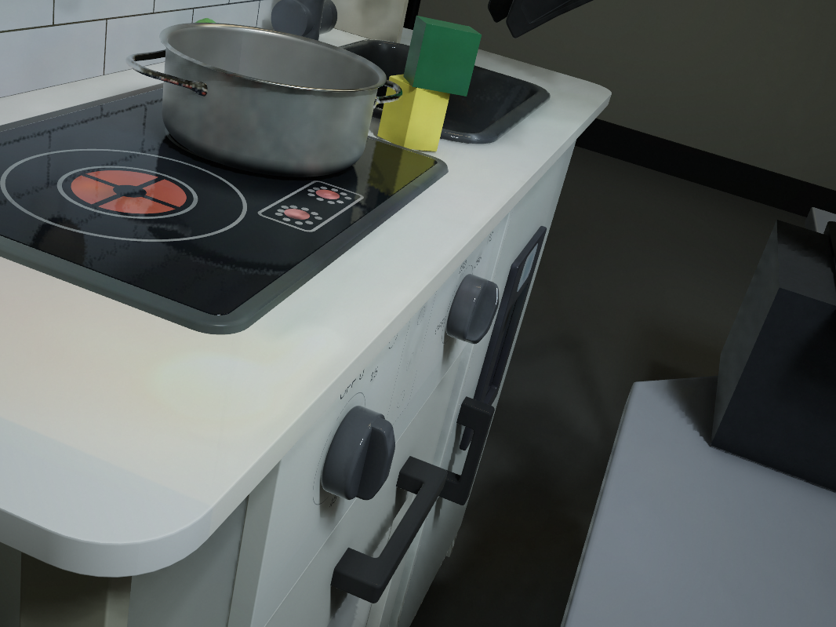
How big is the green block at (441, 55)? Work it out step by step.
Actual size ≈ 4.4 cm
Opposite edges: (434, 91), (449, 22)
Size in the image = √((449 - 434)² + (91 - 22)²) = 71 px
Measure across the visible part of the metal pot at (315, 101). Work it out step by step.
Actual size ≈ 11.8 cm
Opposite edges: (142, 74), (370, 124)
Size in the image = √((370 - 142)² + (124 - 74)²) = 233 px
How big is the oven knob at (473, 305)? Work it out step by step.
Actual size ≈ 3.9 cm
Opposite edges: (461, 340), (484, 278)
Size in the image = √((484 - 461)² + (340 - 278)²) = 66 px
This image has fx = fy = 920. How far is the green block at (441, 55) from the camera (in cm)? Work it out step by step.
Depth = focal length · actual size / size in the image = 920 · 4.4 / 71 = 57.0 cm
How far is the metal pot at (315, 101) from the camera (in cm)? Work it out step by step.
Depth = focal length · actual size / size in the image = 920 · 11.8 / 233 = 46.6 cm
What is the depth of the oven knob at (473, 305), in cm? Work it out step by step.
Depth = focal length · actual size / size in the image = 920 · 3.9 / 66 = 54.4 cm
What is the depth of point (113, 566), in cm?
23.8
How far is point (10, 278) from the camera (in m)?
0.338
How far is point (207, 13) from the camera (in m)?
0.674
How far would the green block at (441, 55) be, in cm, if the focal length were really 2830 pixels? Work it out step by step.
Depth = focal length · actual size / size in the image = 2830 · 4.4 / 71 = 175.4 cm
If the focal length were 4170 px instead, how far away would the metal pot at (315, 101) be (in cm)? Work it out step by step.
Depth = focal length · actual size / size in the image = 4170 · 11.8 / 233 = 211.2 cm
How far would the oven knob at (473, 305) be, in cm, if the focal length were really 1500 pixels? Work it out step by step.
Depth = focal length · actual size / size in the image = 1500 · 3.9 / 66 = 88.6 cm
